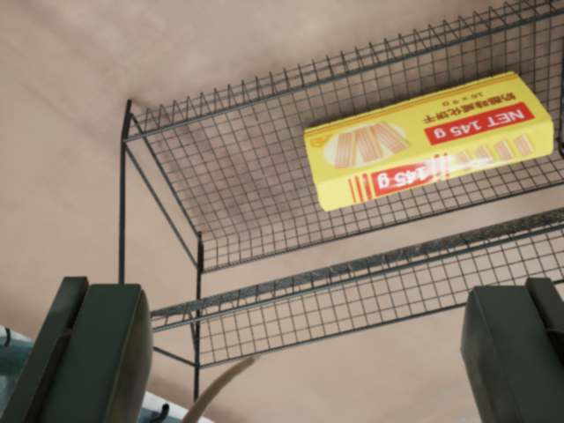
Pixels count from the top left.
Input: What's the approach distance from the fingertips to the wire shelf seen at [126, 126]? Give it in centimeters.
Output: 33.6 centimeters.
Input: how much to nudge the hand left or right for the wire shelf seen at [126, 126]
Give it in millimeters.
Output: 137 millimeters left.
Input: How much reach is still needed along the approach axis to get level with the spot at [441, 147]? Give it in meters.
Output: 0.305 meters.
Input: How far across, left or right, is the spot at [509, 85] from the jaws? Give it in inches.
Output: 7.6 inches right.
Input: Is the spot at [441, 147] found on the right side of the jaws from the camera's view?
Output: Yes.
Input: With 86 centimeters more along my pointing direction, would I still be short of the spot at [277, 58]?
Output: No.
